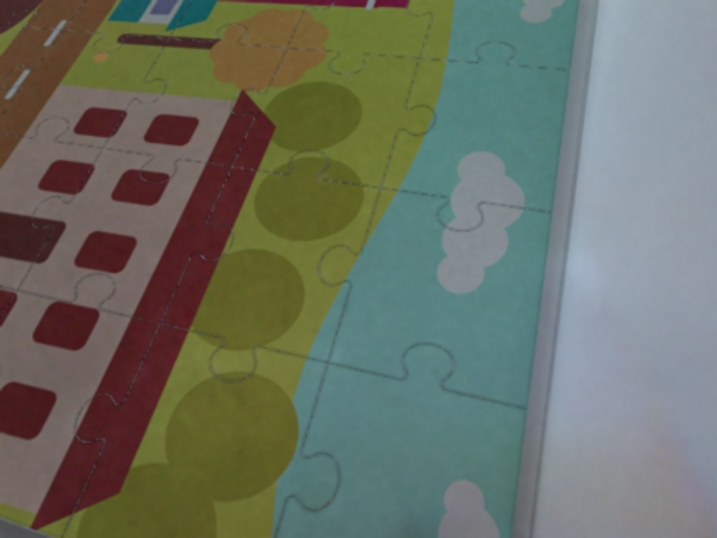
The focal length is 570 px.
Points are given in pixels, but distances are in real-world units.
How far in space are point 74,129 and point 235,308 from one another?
0.094 m

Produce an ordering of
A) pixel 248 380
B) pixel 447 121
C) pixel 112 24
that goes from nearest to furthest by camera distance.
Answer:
1. pixel 248 380
2. pixel 447 121
3. pixel 112 24

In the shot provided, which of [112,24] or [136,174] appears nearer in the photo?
[136,174]

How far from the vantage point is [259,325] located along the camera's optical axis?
0.468 feet

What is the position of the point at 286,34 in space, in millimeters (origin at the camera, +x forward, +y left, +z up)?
(198, 25, 81)

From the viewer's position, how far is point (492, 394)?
0.126m

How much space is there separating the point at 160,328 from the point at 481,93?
113mm

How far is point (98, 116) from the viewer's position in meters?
0.190

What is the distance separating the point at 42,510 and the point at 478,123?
0.147 meters

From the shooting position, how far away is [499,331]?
0.436 ft

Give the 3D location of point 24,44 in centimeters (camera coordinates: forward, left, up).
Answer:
(21.7, 12.6, 8.5)

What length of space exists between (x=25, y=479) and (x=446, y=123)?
14.1 cm

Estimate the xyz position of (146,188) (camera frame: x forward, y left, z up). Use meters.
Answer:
(0.171, 0.063, 0.024)

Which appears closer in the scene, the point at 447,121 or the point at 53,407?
the point at 53,407

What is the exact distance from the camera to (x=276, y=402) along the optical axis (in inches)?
5.20

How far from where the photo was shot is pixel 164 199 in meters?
0.168

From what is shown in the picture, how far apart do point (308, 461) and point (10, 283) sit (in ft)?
0.332

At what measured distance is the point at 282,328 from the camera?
14.1 centimetres

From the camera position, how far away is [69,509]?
126mm

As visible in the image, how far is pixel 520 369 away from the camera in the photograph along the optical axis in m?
0.128

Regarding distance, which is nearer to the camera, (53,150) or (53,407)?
(53,407)

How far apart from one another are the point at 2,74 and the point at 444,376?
19.4 cm

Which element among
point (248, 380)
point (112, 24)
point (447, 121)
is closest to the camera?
point (248, 380)
